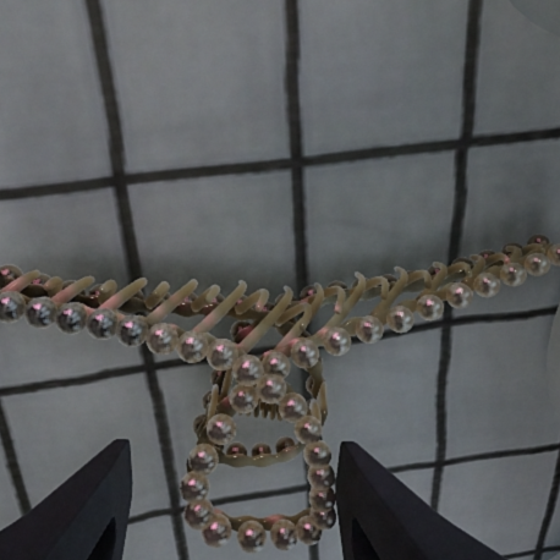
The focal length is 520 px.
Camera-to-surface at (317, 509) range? 9.8 cm
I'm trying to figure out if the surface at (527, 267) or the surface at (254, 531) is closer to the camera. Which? the surface at (254, 531)
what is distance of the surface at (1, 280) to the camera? 9.8 cm
